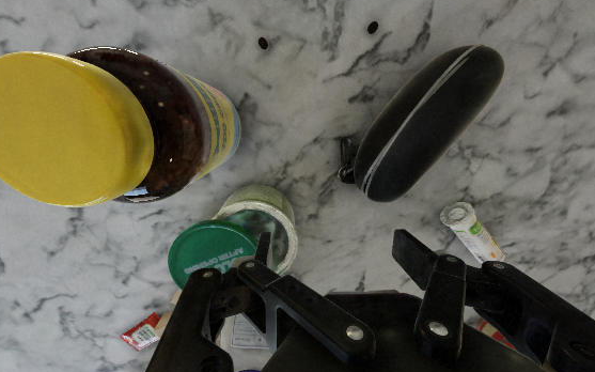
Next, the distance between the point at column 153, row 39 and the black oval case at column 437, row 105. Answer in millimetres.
255 mm or so.

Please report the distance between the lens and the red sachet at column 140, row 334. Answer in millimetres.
291 mm or so.

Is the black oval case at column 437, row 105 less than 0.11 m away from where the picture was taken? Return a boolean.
false

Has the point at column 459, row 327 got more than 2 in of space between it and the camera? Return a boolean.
true

